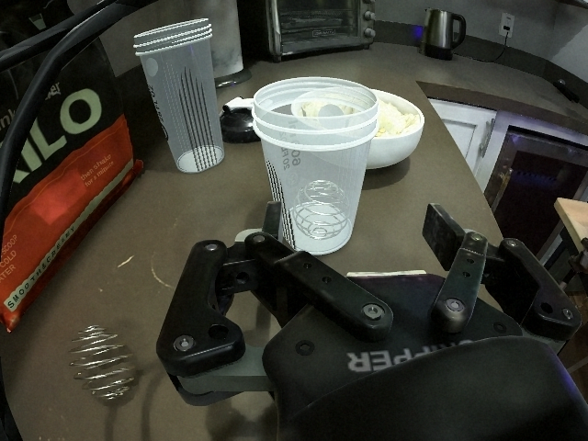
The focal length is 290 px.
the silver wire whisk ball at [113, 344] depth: 0.153 m.
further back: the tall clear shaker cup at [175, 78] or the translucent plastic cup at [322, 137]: The tall clear shaker cup.
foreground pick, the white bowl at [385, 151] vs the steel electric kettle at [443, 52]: The white bowl.
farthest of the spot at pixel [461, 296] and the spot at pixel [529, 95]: The spot at pixel [529, 95].
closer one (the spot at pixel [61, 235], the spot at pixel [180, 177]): The spot at pixel [61, 235].
